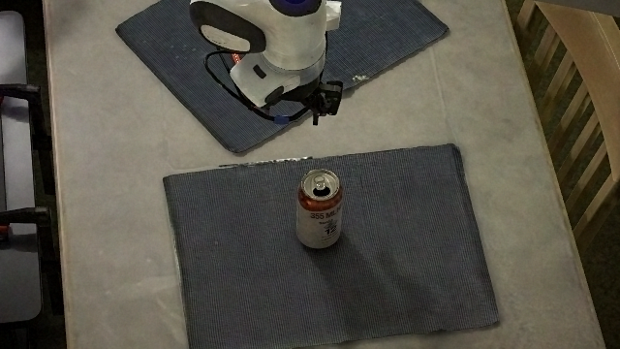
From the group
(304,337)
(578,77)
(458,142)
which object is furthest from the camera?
(578,77)

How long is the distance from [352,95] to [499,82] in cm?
23.6

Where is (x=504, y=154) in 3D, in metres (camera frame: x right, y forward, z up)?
(0.298, 2.652, 0.030)

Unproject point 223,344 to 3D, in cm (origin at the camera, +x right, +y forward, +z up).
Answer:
(-12.2, 243.1, -23.9)

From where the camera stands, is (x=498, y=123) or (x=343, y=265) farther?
(x=498, y=123)

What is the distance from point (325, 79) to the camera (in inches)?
107.50

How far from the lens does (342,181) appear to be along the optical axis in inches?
102.74

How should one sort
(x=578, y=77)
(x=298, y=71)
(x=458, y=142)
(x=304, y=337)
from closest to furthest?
(x=298, y=71) → (x=304, y=337) → (x=458, y=142) → (x=578, y=77)

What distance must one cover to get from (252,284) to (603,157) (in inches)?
22.99

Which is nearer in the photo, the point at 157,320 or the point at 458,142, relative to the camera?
the point at 157,320

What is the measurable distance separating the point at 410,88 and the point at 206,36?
1.819ft

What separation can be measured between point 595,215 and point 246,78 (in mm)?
653

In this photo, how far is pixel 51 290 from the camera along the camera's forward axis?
2.708 m

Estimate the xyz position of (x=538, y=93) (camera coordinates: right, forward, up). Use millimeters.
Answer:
(490, 3713, 174)

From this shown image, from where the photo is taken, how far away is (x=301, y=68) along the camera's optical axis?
7.493ft

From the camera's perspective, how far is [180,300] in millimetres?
2477

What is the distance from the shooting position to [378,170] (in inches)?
103.33

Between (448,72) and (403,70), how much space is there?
0.071m

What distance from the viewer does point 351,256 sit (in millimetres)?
2527

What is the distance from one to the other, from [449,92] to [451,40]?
111 millimetres

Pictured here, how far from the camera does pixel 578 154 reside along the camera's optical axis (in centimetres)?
273.6

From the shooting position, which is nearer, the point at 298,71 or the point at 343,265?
the point at 298,71

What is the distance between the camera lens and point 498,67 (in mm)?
2759
